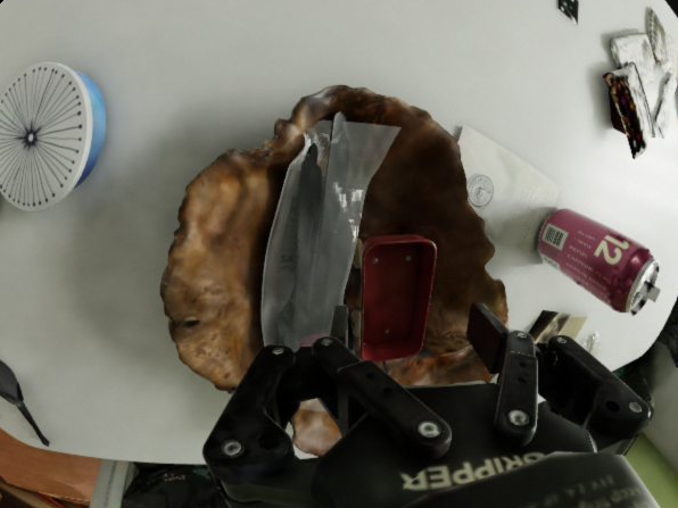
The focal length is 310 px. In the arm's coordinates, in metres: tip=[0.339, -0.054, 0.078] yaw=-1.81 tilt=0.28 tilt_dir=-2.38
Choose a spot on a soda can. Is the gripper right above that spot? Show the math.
Soda can: at (604, 272)
Where the gripper would land: (378, 273)
Error right in the picture ≈ 0.187 m
Error up in the picture ≈ 0.009 m
Picture right, in the arm's axes = (cos(yaw), sin(yaw)) = (cos(-1.81), sin(-1.81)) = (-0.237, -0.972)
Picture up, in the arm's axes = (-sin(yaw), cos(yaw)) = (0.972, -0.237)
Move = error right × picture right + error up × picture up = 0.187 × (-0.237, -0.972) + 0.009 × (0.972, -0.237) = (-0.036, -0.184) m
Goal = tip + move = (0.339, -0.054) + (-0.036, -0.184) = (0.303, -0.238) m
Distance to move = √((-0.036)² + (-0.184)²) = 0.187 m
Lined up (within 0.02 m)? 0.187 ≥ 0.02, so no
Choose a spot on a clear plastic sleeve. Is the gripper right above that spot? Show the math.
Clear plastic sleeve: at (335, 181)
Where the gripper would land: (378, 273)
Error right in the picture ≈ -0.029 m
Error up in the picture ≈ 0.066 m
Picture right, in the arm's axes = (cos(yaw), sin(yaw)) = (cos(-1.81), sin(-1.81)) = (-0.237, -0.972)
Picture up, in the arm's axes = (-sin(yaw), cos(yaw)) = (0.972, -0.237)
Move = error right × picture right + error up × picture up = -0.029 × (-0.237, -0.972) + 0.066 × (0.972, -0.237) = (0.071, 0.013) m
Goal = tip + move = (0.339, -0.054) + (0.071, 0.013) = (0.410, -0.041) m
Distance to move = √(0.071² + 0.013²) = 0.072 m
Lined up (within 0.02 m)? 0.072 ≥ 0.02, so no
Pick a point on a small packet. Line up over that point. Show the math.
Small packet: at (625, 106)
Where the gripper would land: (378, 273)
Error right in the picture ≈ 0.291 m
Error up in the picture ≈ 0.169 m
Picture right, in the arm's axes = (cos(yaw), sin(yaw)) = (cos(-1.81), sin(-1.81)) = (-0.237, -0.972)
Picture up, in the arm's axes = (-sin(yaw), cos(yaw)) = (0.972, -0.237)
Move = error right × picture right + error up × picture up = 0.291 × (-0.237, -0.972) + 0.169 × (0.972, -0.237) = (0.095, -0.323) m
Goal = tip + move = (0.339, -0.054) + (0.095, -0.323) = (0.434, -0.377) m
Distance to move = √(0.095² + (-0.323)²) = 0.337 m
Already lined up (within 0.02 m)? 0.337 ≥ 0.02, so no
